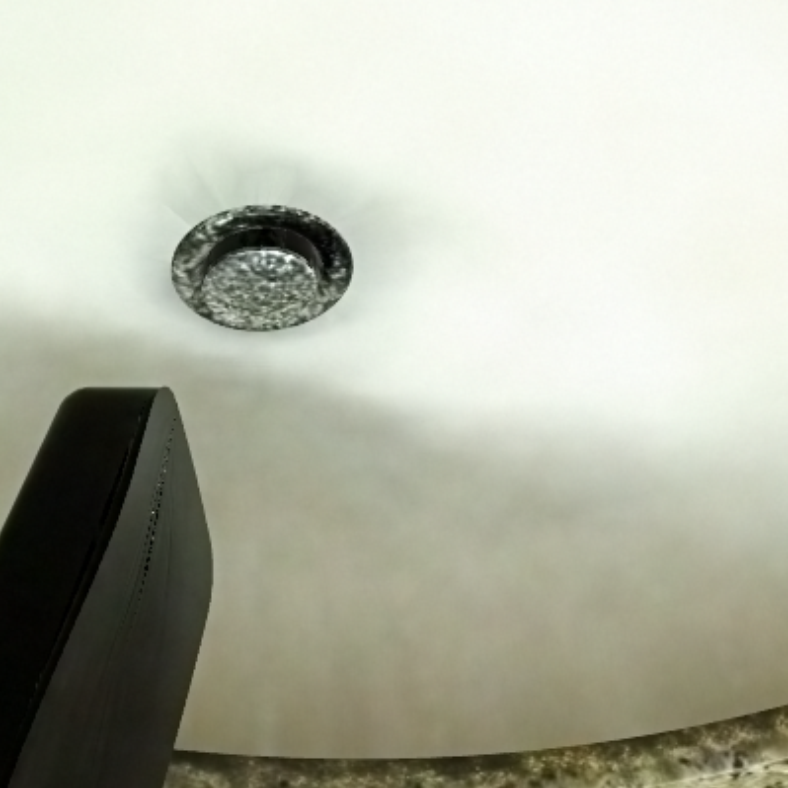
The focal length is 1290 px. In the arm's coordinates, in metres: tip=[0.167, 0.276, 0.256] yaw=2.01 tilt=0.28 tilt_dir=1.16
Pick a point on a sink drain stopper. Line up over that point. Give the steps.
Sink drain stopper: at (271, 285)
Where the gripper would land: above the image
Offset right in the image ≈ -0.049 m
Offset up in the image ≈ -0.224 m
Image right, in the arm's axes = (cos(yaw), sin(yaw)) = (cos(2.01), sin(2.01)) = (-0.425, 0.905)
Image up, in the arm's axes = (-sin(yaw), cos(yaw)) = (-0.905, -0.425)
Move = offset right × image right + offset up × image up = -0.049 × (-0.425, 0.905) + (-0.224) × (-0.905, -0.425) = (0.224, 0.051) m
Target = tip + move = (0.167, 0.276) + (0.224, 0.051) = (0.391, 0.327) m
Distance to move = √(0.224² + 0.051²) = 0.230 m
Already lined up (within 0.02 m)? 0.230 ≥ 0.02, so no
